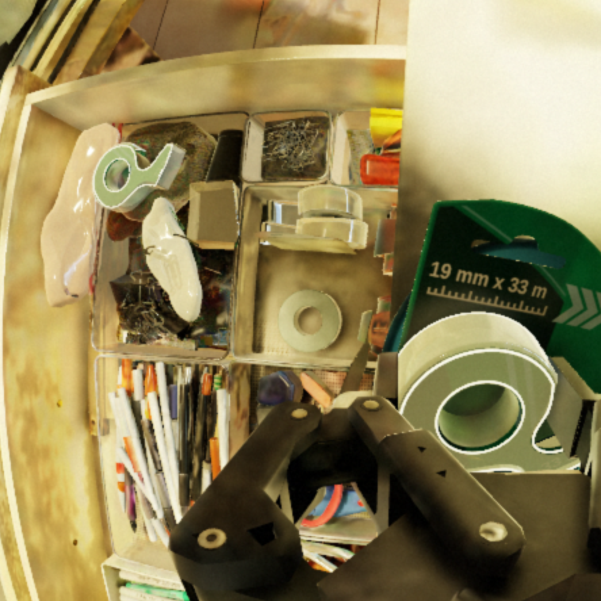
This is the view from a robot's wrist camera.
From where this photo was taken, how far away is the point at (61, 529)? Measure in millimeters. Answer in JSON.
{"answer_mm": 413}
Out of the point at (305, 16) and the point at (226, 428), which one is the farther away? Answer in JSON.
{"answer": "point at (305, 16)"}
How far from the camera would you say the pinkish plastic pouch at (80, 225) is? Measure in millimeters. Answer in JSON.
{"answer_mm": 417}
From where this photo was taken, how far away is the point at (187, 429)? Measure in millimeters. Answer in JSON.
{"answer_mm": 419}
